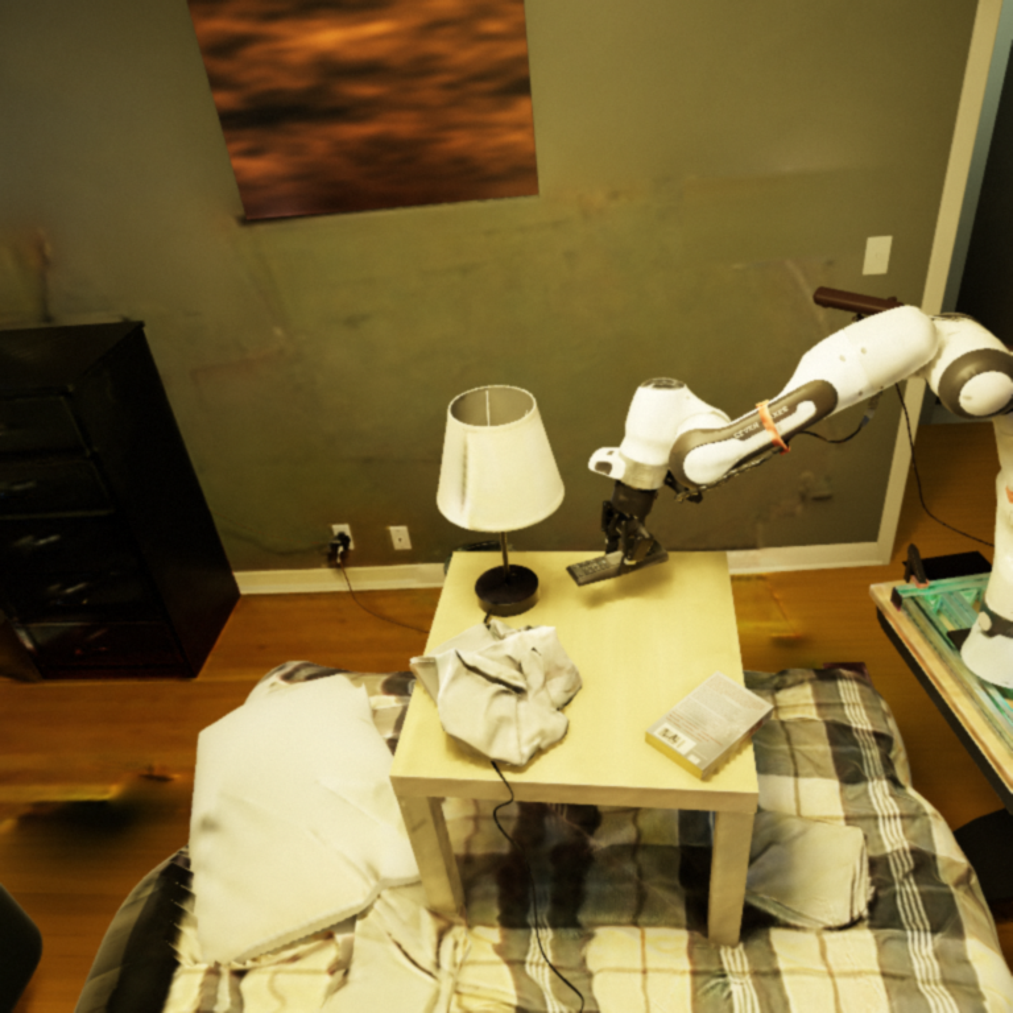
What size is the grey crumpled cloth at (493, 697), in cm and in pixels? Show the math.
Actual span ~ 23.2 cm
Opposite edges: (442, 725), (568, 658)
Span in the image = sqrt((568 - 442)**2 + (725 - 658)**2) = 143 px
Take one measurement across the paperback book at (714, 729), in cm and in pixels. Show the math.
Actual span ~ 11.1 cm
Opposite edges: (684, 696), (734, 751)
Span in the image = sqrt((734 - 684)**2 + (751 - 696)**2) = 74 px
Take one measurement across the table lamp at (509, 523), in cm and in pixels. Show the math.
Actual span ~ 41.9 cm
Opposite edges: (466, 392), (536, 603)
Span in the image = sqrt((536 - 466)**2 + (603 - 392)**2) = 222 px
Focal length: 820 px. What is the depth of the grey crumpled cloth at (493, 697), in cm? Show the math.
Distance from the camera = focal length * actual span / span in the image = 820 * 23.2 / 143 = 133.0 cm
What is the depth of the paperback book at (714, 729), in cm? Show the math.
Distance from the camera = focal length * actual span / span in the image = 820 * 11.1 / 74 = 123.0 cm
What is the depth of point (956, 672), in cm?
154.5
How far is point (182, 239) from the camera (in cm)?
262.3
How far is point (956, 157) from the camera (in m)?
2.32
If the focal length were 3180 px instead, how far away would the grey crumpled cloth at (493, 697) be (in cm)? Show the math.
Distance from the camera = focal length * actual span / span in the image = 3180 * 23.2 / 143 = 515.9 cm
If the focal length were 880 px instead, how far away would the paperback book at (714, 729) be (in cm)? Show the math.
Distance from the camera = focal length * actual span / span in the image = 880 * 11.1 / 74 = 132.0 cm
